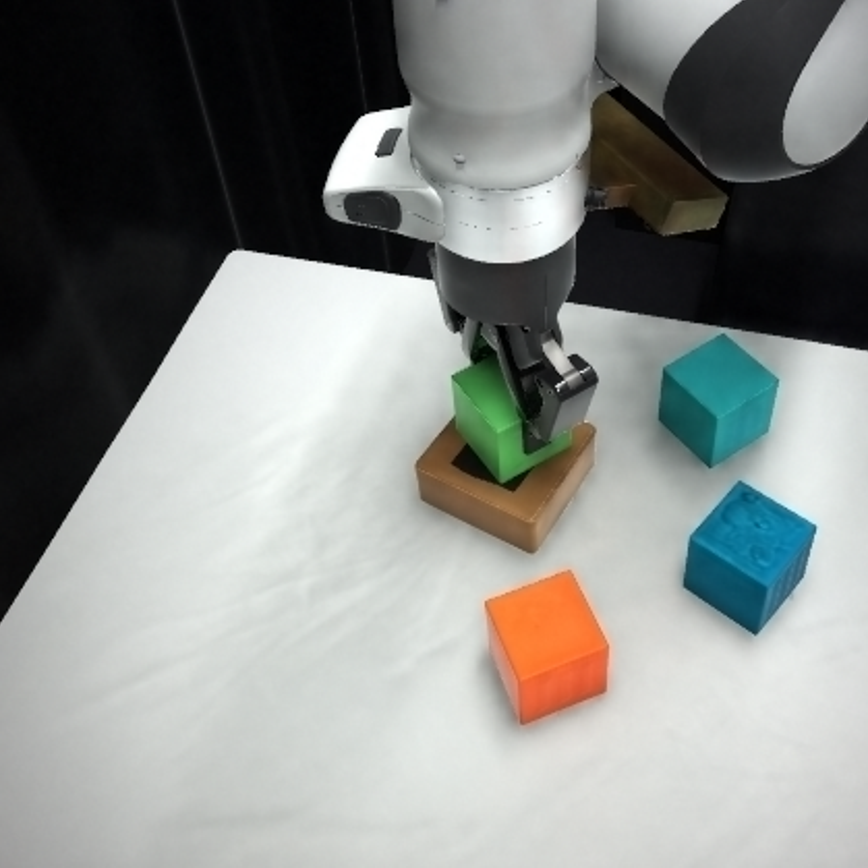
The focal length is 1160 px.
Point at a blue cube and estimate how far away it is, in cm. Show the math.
Pixel: (767, 545)
Edges: (713, 606), (780, 505)
Apparent span = sqrt((780 - 713)^2 + (606 - 505)^2) = 121 px
Real span: about 7.4 cm
Depth = focal length * real span / apparent span = 1160 * 7.4 / 121 = 70.9 cm
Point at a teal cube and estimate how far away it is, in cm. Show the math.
Pixel: (703, 411)
Edges: (677, 358), (758, 439)
Apparent span = sqrt((758 - 677)^2 + (439 - 358)^2) = 115 px
Real span: about 8.0 cm
Depth = focal length * real span / apparent span = 1160 * 8.0 / 115 = 80.7 cm
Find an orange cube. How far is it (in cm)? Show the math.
Pixel: (527, 632)
Edges: (525, 586), (572, 706)
Apparent span = sqrt((572 - 525)^2 + (706 - 586)^2) = 129 px
Real span: about 7.5 cm
Depth = focal length * real span / apparent span = 1160 * 7.5 / 129 = 67.4 cm
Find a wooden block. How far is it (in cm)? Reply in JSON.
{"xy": [456, 477], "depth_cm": 72.7}
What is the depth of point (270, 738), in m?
0.657
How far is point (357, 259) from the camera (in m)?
1.733
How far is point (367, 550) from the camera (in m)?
0.739
